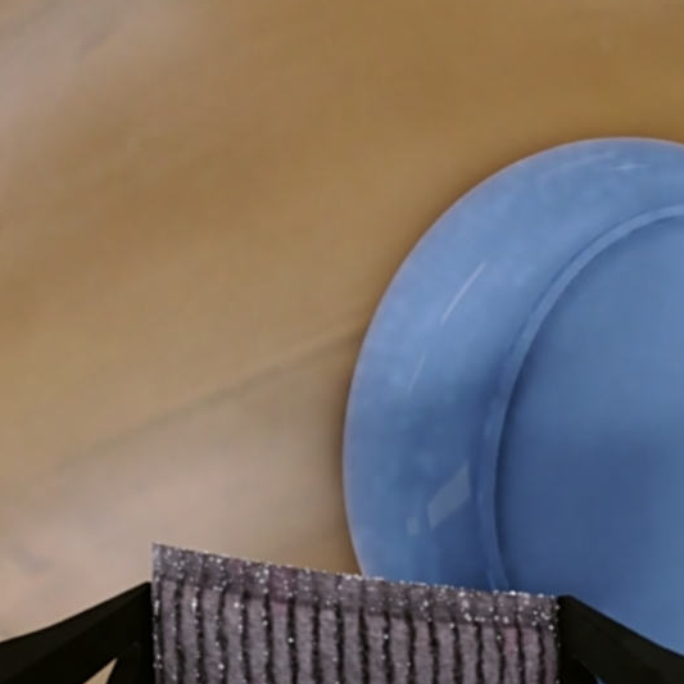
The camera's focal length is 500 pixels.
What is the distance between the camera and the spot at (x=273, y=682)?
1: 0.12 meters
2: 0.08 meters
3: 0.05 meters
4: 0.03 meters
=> 2
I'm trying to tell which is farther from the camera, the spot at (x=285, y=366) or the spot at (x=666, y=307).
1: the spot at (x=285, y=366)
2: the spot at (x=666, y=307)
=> 1
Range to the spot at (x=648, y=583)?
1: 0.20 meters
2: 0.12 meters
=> 2
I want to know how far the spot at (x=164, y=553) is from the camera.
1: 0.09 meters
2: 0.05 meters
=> 1
